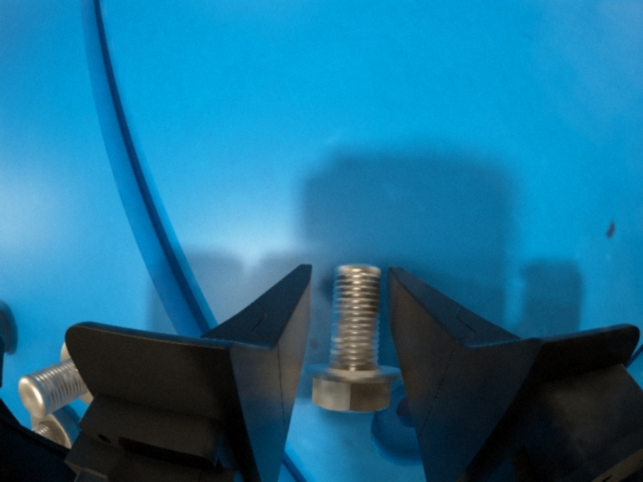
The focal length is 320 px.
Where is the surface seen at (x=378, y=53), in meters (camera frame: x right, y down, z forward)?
(0.024, -0.080, 0.120)

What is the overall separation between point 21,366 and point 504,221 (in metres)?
0.255

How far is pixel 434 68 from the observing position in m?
0.120

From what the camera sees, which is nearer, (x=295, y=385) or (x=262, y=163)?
(x=295, y=385)

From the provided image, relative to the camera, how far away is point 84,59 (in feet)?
0.401

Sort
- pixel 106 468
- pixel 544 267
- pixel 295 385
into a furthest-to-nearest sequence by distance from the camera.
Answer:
pixel 544 267, pixel 295 385, pixel 106 468

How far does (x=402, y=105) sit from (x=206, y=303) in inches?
4.33

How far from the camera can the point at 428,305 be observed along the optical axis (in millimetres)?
76

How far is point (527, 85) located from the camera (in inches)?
4.70

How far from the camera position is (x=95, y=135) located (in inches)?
4.72

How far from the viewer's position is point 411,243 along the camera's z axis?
0.382 feet

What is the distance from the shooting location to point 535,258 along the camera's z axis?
0.380 feet

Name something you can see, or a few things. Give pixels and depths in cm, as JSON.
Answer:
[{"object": "metal fastener", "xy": [386, 374], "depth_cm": 8.6}, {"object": "silver bolt", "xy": [52, 387], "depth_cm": 7.6}]

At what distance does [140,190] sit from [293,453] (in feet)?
0.433

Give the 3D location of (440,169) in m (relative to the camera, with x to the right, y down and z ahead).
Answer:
(0.046, -0.028, 0.118)

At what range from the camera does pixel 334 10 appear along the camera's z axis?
0.398ft

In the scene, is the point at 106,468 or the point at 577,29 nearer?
the point at 106,468

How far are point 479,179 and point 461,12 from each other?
3.52 inches
